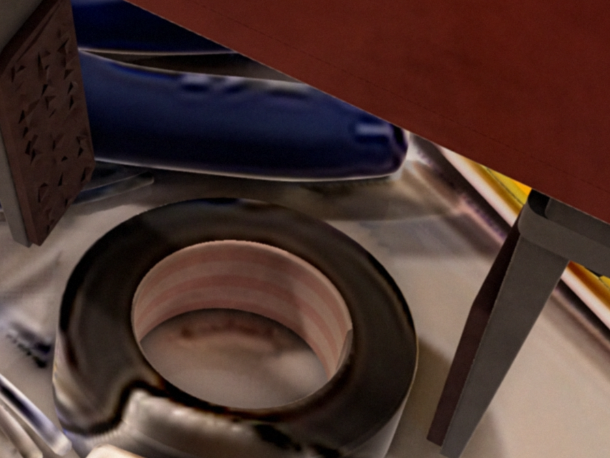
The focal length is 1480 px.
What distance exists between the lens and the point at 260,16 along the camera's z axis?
151 millimetres

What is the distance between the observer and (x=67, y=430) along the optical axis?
0.260 m

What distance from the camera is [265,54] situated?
0.157 meters

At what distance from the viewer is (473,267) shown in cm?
31.4

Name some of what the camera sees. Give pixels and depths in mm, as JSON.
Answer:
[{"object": "black tape roll", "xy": [260, 263], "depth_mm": 282}]

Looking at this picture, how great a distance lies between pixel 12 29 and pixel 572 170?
0.105 meters

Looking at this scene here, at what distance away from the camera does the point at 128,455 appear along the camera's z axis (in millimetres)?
219

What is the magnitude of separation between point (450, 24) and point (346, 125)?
0.570 feet

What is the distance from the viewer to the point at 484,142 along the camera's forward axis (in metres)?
0.150

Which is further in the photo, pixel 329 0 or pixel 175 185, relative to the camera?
pixel 175 185

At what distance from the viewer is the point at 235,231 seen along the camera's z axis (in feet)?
0.919

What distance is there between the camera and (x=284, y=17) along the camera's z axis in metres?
0.150

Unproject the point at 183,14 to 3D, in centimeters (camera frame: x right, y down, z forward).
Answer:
(-1.3, -2.3, 15.8)

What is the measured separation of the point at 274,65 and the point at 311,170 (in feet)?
0.508

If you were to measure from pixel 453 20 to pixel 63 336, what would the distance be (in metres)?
0.136

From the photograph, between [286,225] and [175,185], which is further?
[175,185]

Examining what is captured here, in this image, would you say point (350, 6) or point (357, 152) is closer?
point (350, 6)

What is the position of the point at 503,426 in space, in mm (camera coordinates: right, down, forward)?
(38, 38, 285)
